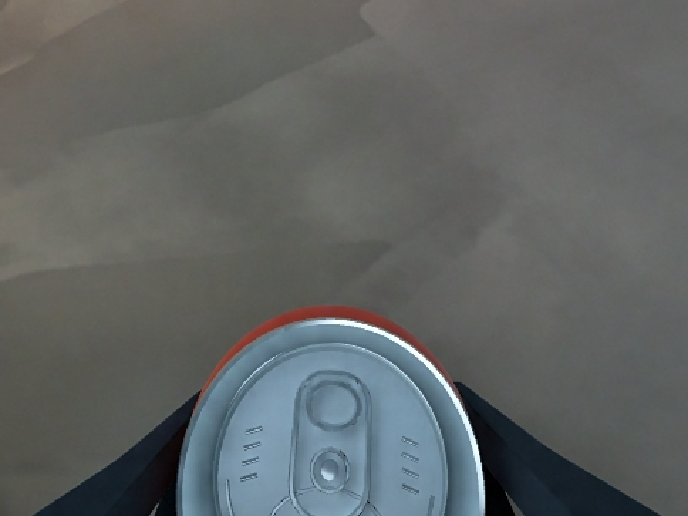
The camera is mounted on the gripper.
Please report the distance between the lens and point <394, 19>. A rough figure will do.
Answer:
28 cm.
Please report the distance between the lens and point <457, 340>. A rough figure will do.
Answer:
23 cm.
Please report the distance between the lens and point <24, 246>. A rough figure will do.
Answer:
23 cm.
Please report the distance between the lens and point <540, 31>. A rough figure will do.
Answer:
28 cm.
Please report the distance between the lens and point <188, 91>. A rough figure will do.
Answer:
26 cm.
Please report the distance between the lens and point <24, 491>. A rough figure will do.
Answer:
21 cm.
